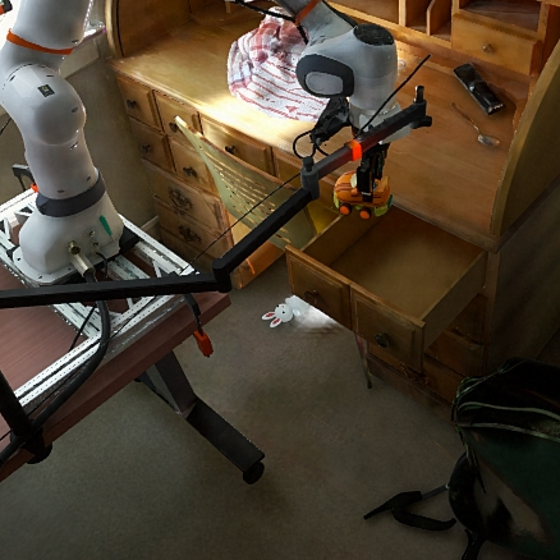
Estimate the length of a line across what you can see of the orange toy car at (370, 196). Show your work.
Real size ~ 11.9 cm
Opposite edges: (333, 189), (392, 201)
Apparent size = sqrt((392 - 333)**2 + (201 - 189)**2) = 60 px
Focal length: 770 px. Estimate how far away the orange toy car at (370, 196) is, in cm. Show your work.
Distance = focal length * real size / apparent size = 770 * 11.9 / 60 = 152.7 cm
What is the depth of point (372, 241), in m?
1.78
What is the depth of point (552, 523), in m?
1.67
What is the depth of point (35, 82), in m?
1.27
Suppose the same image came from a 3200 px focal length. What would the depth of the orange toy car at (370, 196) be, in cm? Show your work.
Distance = focal length * real size / apparent size = 3200 * 11.9 / 60 = 634.7 cm
